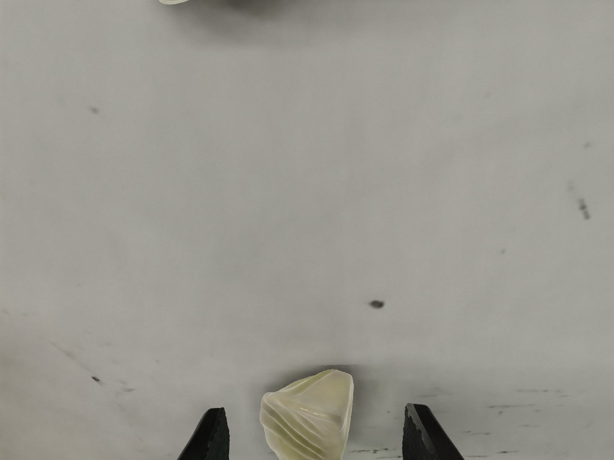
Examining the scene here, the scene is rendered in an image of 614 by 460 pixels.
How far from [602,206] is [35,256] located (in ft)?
0.502

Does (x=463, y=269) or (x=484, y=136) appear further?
(x=463, y=269)

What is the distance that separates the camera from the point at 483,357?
14.4 centimetres

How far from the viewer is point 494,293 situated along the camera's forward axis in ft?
0.417

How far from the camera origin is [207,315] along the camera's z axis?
5.15 inches

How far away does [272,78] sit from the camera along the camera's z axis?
91 millimetres

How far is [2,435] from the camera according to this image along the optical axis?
0.548 ft

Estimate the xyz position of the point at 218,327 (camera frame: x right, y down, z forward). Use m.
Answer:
(-0.028, 0.031, 0.134)

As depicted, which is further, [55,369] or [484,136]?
[55,369]

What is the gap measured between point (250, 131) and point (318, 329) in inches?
2.68

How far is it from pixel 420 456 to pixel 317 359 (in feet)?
0.142

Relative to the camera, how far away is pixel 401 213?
111 mm

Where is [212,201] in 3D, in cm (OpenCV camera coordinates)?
(-2.4, -0.7, 10.8)

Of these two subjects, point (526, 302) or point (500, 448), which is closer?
point (526, 302)

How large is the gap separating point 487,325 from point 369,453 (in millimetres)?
83

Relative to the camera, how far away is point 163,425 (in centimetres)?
16.4

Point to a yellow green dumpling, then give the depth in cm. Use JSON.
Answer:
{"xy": [320, 407], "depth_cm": 11.5}

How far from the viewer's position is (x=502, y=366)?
0.146 m
